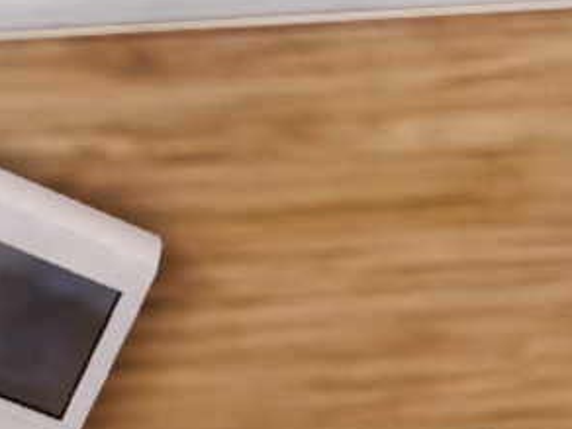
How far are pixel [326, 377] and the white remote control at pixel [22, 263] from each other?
2.4 in
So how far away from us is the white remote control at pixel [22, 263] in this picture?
6.8 in
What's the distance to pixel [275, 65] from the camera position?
7.0 in
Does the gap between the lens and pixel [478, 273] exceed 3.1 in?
yes
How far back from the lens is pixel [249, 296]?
7.6 in
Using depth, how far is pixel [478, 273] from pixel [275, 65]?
2.1 in
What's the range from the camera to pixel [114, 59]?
7.0 in
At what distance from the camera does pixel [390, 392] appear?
7.9 in
